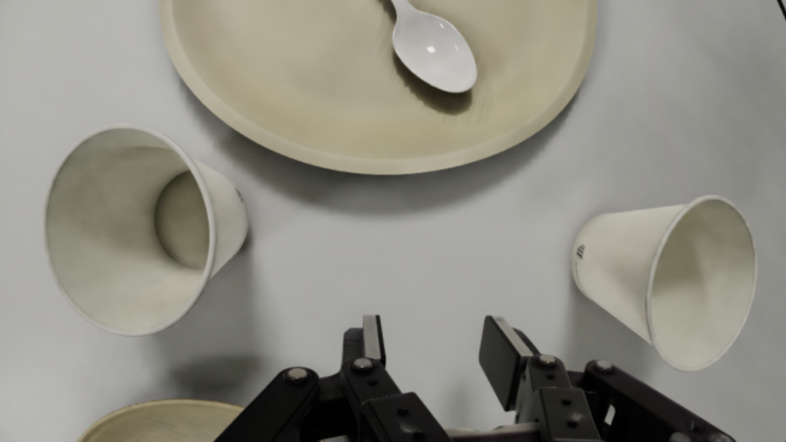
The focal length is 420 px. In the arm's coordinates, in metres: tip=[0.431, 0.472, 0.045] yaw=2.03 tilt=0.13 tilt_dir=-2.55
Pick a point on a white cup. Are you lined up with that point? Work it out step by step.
White cup: at (127, 184)
Going straight down, the gripper lands at: (410, 298)
Error right in the picture ≈ -0.140 m
Error up in the picture ≈ 0.062 m
Picture right, in the arm's axes = (cos(yaw), sin(yaw)) = (cos(2.03), sin(2.03)) = (-0.443, 0.896)
Picture up, in the arm's axes = (-sin(yaw), cos(yaw)) = (-0.896, -0.443)
Move = error right * picture right + error up * picture up = -0.140 * (-0.443, 0.896) + 0.062 * (-0.896, -0.443) = (0.006, -0.153) m
Goal = tip + move = (0.431, 0.472) + (0.006, -0.153) = (0.437, 0.319) m
Length of the move = sqrt(0.006^2 + (-0.153)^2) = 0.153 m
Lined up (within 0.02 m)? 0.153 >= 0.02, so no
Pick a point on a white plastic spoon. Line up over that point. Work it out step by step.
White plastic spoon: at (412, 38)
Going straight down, the gripper lands at: (410, 298)
Error right in the picture ≈ -0.002 m
Error up in the picture ≈ 0.143 m
Picture right, in the arm's axes = (cos(yaw), sin(yaw)) = (cos(2.03), sin(2.03)) = (-0.443, 0.896)
Picture up, in the arm's axes = (-sin(yaw), cos(yaw)) = (-0.896, -0.443)
Move = error right * picture right + error up * picture up = -0.002 * (-0.443, 0.896) + 0.143 * (-0.896, -0.443) = (-0.127, -0.065) m
Goal = tip + move = (0.431, 0.472) + (-0.127, -0.065) = (0.304, 0.407) m
Length of the move = sqrt((-0.127)^2 + (-0.065)^2) = 0.143 m
Already lined up (within 0.02 m)? 0.143 >= 0.02, so no
